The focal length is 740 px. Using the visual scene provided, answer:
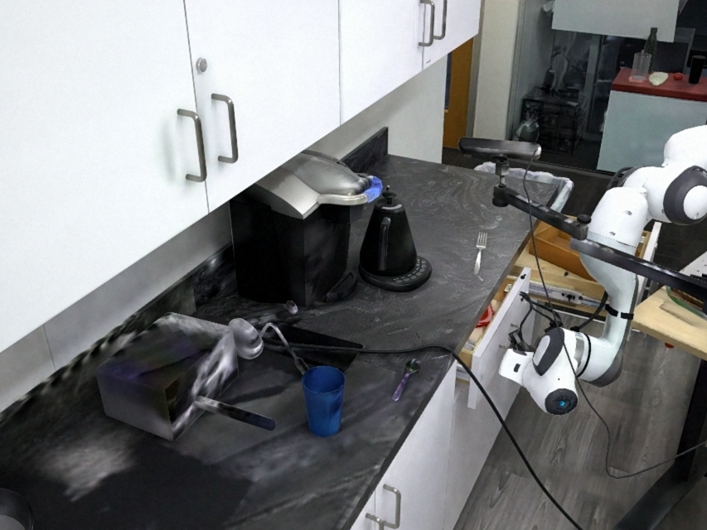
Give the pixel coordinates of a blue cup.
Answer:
(324, 415)

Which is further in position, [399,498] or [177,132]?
[399,498]

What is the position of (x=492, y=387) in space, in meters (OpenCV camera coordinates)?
(0.415, 0.364, 2.193)

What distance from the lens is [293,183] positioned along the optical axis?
164.8 centimetres

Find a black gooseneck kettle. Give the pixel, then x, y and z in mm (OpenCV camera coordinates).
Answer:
(387,246), at (83, -46, 1803)

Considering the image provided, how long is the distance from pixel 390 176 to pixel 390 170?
0.180ft

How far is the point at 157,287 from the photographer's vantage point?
163.0 cm

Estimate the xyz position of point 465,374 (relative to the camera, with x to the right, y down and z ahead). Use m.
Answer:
(0.266, 0.261, 1.754)

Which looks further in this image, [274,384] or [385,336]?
[385,336]

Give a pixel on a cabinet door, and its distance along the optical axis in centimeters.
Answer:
(374,72), 163.3 centimeters

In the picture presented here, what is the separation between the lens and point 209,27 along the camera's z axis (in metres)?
1.087

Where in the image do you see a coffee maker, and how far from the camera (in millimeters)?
(297, 209), 1619 millimeters

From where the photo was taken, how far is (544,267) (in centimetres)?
222.5

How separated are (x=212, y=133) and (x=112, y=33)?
0.259 meters

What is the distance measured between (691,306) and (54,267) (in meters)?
1.405

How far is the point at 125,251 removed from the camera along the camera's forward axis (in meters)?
1.034

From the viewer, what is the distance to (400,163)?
252.8 cm

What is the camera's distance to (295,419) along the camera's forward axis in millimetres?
1434

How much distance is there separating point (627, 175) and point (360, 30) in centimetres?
65.4

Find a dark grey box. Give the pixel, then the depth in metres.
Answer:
(164, 356), 1.400 metres

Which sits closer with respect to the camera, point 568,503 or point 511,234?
point 511,234

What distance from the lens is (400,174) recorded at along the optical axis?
2450mm
